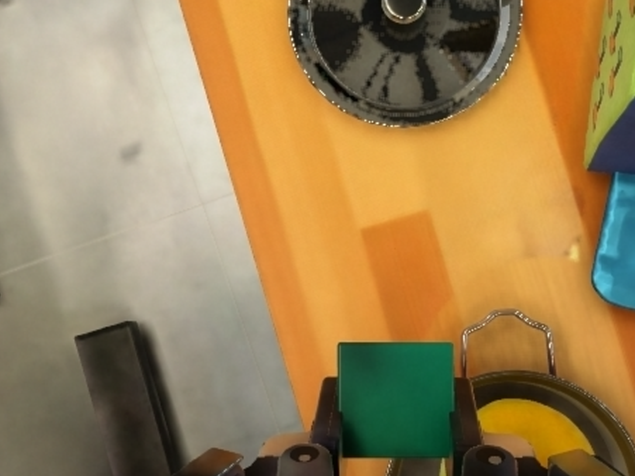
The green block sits 18.2 centimeters from the camera.
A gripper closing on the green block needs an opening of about 2.9 centimeters.
